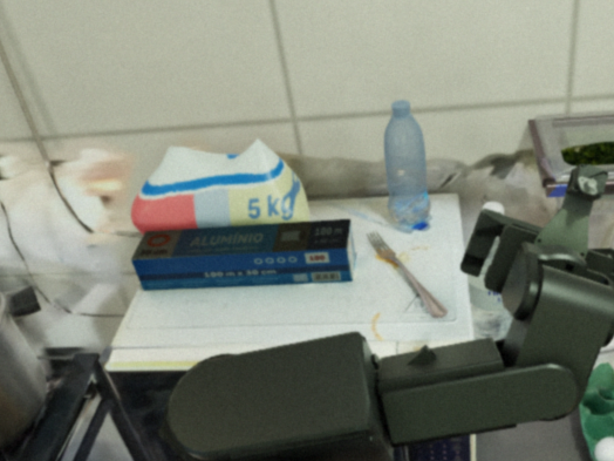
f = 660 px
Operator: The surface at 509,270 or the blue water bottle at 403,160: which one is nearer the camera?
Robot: surface at 509,270
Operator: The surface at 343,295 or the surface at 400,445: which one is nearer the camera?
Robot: surface at 400,445
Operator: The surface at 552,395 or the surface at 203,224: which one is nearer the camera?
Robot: surface at 552,395
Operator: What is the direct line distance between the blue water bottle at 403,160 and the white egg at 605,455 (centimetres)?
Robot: 52.2
